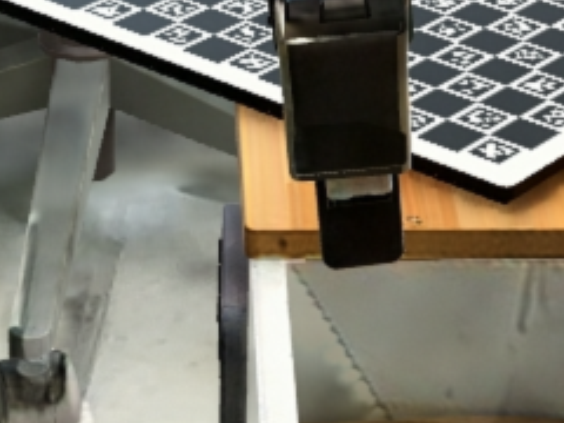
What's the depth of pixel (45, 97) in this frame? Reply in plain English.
The distance between the lens and pixel (45, 97) is 6.5 feet.
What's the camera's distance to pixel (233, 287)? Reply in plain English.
The photo places pixel (233, 287) at a depth of 3.3 feet.
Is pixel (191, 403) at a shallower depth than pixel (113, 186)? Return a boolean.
true
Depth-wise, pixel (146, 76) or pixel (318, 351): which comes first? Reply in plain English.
Out of pixel (146, 76) and pixel (318, 351), closest to the camera is pixel (318, 351).
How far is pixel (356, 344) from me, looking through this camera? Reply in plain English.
Pixel (356, 344) lies at roughly 2.8 feet from the camera.
